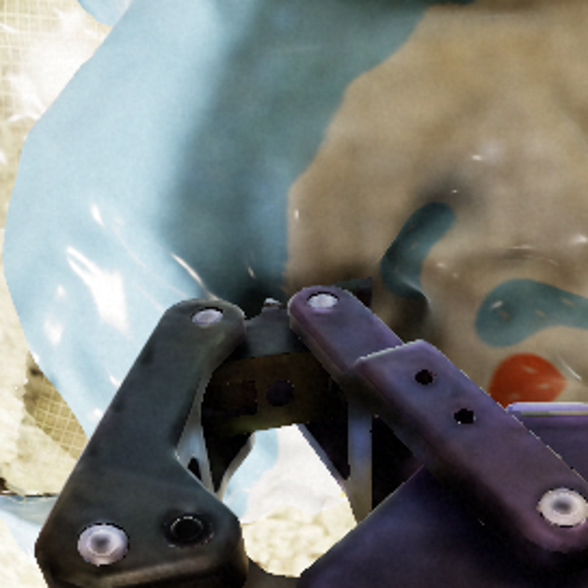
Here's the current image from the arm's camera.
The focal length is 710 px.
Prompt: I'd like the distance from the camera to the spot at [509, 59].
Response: Approximately 11.9 centimetres.

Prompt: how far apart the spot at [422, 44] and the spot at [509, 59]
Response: Roughly 1.7 centimetres in a straight line.

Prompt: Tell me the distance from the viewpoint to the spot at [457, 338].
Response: The depth is 12.4 centimetres.

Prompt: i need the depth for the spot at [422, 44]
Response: That's 11.7 centimetres.

